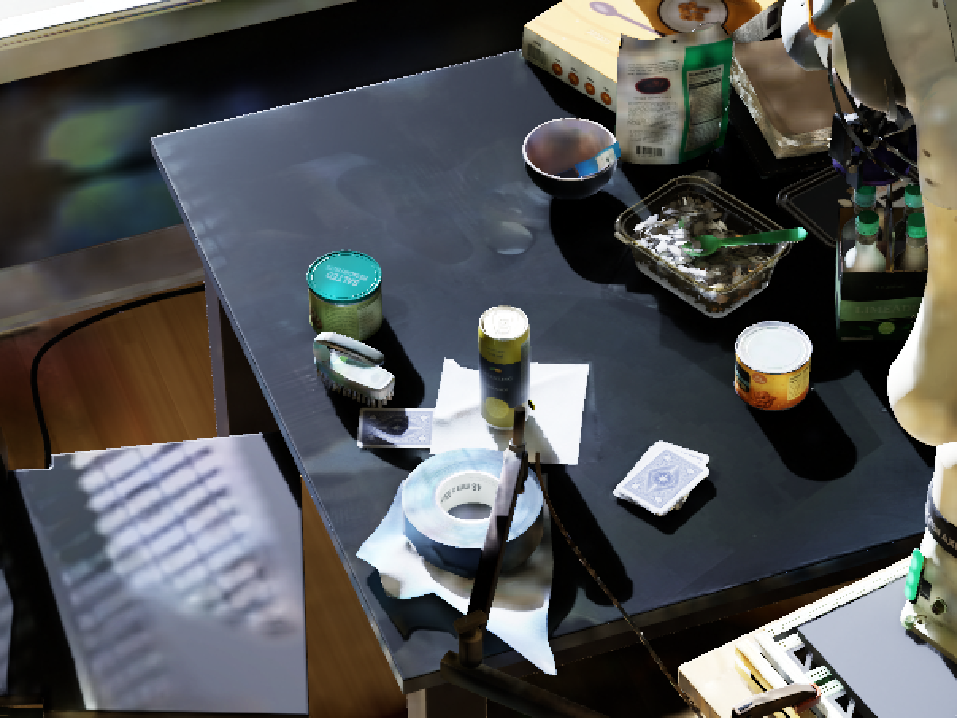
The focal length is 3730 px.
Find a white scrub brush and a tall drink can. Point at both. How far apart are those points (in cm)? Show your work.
White scrub brush: at (359, 372), depth ~ 422.3 cm
Tall drink can: at (510, 377), depth ~ 413.4 cm
Difference in the image plane ~ 17.3 cm
Depth difference = 422.3 - 413.4 = 8.9 cm
Total distance = sqrt(difference in the image plane**2 + depth difference**2) = sqrt(17.3**2 + 8.9**2) = 19.5 cm
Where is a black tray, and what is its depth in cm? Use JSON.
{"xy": [799, 162], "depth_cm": 448.5}
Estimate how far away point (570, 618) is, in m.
3.988
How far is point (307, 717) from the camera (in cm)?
427.2
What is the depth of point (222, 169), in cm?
452.4
